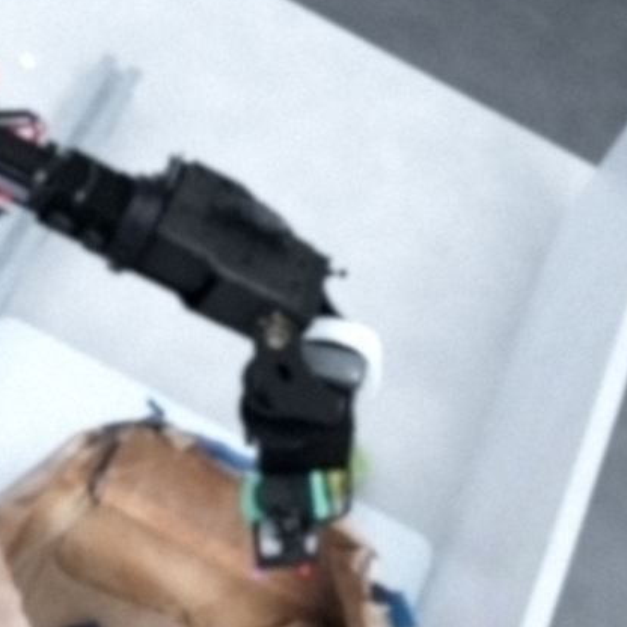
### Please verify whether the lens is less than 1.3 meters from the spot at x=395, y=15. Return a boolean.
false

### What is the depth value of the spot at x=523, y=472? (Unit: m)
The spot at x=523, y=472 sits about 1.24 meters away.

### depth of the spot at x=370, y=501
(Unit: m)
It's roughly 1.39 meters from the lens.

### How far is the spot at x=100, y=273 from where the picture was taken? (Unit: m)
Somewhere near 1.42 meters.

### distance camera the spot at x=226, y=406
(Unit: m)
1.39 meters or so.

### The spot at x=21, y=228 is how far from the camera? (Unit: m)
The depth is 1.39 meters.

